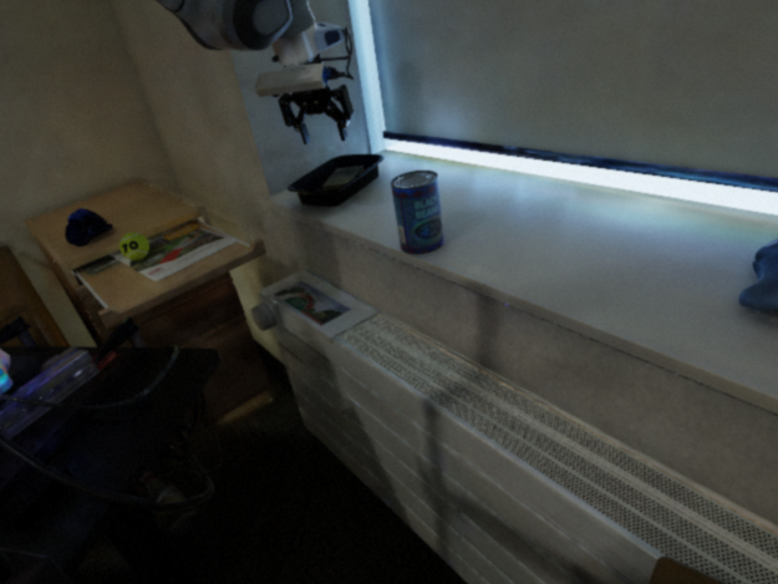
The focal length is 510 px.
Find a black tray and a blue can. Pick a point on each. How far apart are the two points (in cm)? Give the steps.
Black tray: pixel (303, 187), depth ~ 114.6 cm
Blue can: pixel (408, 209), depth ~ 79.3 cm
Gap across the image ~ 23.9 cm
Depth gap = 114.6 - 79.3 = 35.3 cm
Total distance = sqrt(gap across the image**2 + depth gap**2) = sqrt(23.9**2 + 35.3**2) = 42.6 cm
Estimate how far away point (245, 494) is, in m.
1.498
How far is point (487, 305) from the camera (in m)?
0.765
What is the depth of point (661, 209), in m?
0.796
